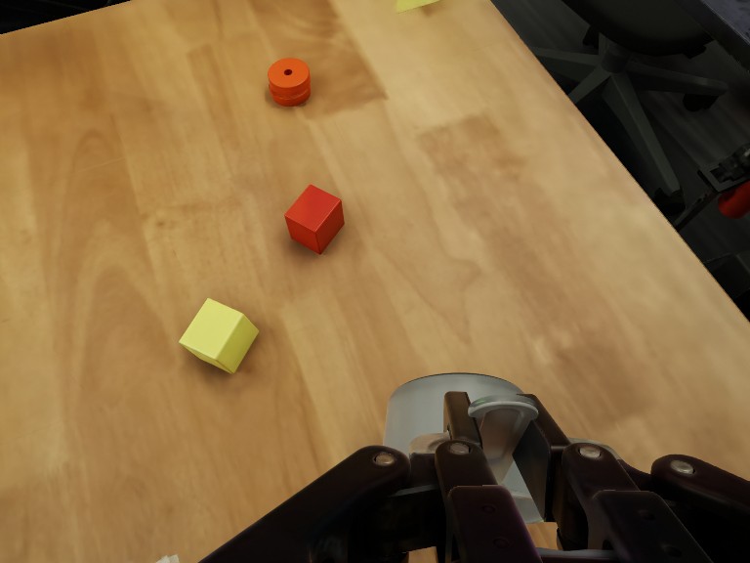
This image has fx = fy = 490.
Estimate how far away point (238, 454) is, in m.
0.307
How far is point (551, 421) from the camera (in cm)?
13.8
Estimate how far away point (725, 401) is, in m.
0.319
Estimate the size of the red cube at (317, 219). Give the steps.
True span ≈ 4.1 cm
Edges: (294, 202), (336, 234)
Apparent span = √((336 - 294)² + (234 - 202)²) = 53 px
